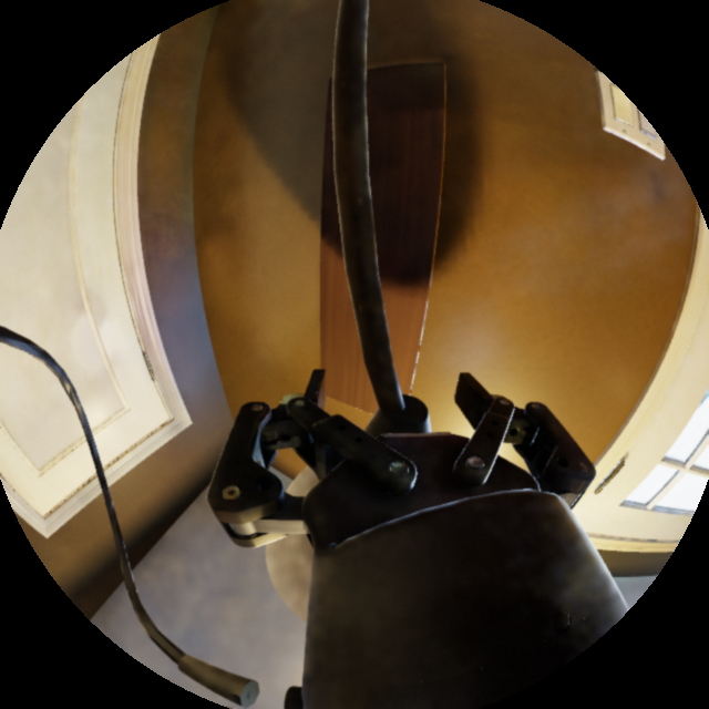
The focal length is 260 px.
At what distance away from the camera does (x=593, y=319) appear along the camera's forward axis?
0.266 metres

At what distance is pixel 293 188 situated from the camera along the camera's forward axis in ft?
1.354

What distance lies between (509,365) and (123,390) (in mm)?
925

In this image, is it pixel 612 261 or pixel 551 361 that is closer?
pixel 612 261

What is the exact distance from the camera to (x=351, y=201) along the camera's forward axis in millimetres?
100

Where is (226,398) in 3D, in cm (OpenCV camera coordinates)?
(-49.9, 17.1, 91.5)

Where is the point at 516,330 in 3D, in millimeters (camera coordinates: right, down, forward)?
(247, -36, 340)

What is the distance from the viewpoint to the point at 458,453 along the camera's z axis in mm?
86

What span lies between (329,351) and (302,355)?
0.090 metres

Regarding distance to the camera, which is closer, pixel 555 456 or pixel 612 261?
pixel 555 456

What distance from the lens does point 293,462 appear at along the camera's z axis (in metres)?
0.869

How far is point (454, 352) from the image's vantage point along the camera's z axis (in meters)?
0.409

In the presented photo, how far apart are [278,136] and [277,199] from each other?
0.140 m

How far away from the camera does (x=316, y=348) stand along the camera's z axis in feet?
1.829

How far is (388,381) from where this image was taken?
137 mm

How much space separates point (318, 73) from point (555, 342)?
24.67 inches

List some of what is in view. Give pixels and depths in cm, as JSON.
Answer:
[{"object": "floor lamp", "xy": [345, 81], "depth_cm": 7.1}]

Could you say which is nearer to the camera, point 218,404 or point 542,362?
point 542,362
